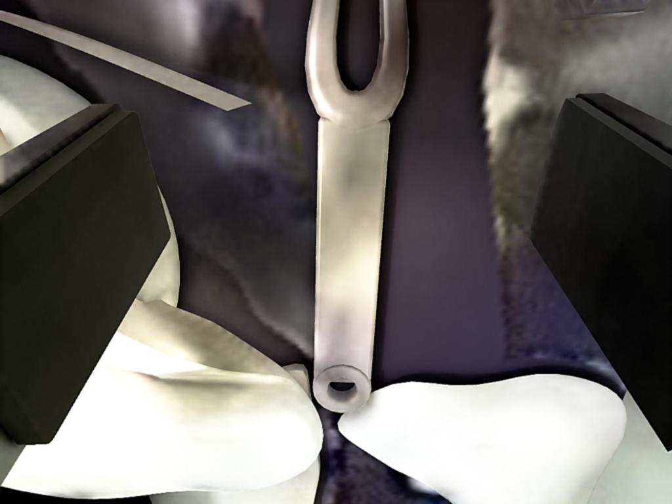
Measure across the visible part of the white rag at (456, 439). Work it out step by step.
Actual size ≈ 9.7 cm
Edge pixels: (347, 439), (622, 439)
Size in pixels = 622 − 347 = 275 px
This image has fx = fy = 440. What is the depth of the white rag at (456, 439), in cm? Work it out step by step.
Distance from the camera = focal length × actual size ÷ size in pixels = 440 × 9.7 ÷ 275 = 15.5 cm
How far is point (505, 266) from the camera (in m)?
0.140
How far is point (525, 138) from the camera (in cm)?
12.5
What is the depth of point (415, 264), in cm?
14.0
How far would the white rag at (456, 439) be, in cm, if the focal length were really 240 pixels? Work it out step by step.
Distance from the camera = focal length × actual size ÷ size in pixels = 240 × 9.7 ÷ 275 = 8.5 cm
